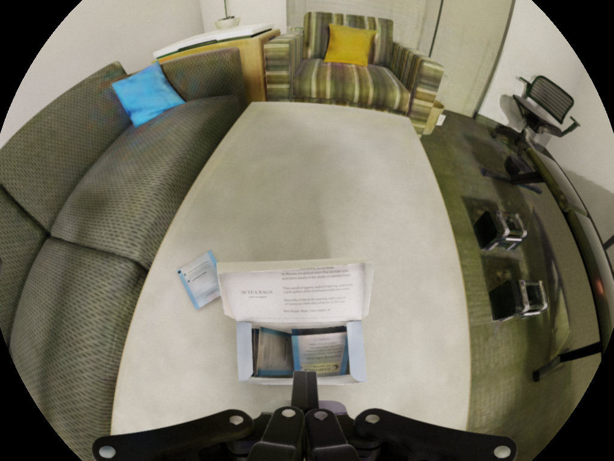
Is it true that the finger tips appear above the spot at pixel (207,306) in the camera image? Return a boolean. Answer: false
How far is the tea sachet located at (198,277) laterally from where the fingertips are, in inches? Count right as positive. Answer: -6.7
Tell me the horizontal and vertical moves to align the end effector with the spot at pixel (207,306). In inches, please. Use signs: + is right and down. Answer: -5.8, -0.1
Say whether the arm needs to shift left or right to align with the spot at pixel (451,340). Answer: right
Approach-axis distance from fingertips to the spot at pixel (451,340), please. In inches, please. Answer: 6.6
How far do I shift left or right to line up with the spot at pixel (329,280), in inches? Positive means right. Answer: 0.9
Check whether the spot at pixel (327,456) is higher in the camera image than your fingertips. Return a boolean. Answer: false
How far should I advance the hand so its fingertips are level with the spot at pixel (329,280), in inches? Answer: 3.4
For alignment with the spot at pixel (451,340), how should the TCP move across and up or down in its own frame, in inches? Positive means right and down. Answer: 8.8, 2.3
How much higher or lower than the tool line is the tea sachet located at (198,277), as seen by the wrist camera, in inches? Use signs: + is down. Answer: -1.7
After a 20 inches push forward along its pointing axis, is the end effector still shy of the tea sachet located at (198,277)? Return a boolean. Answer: false
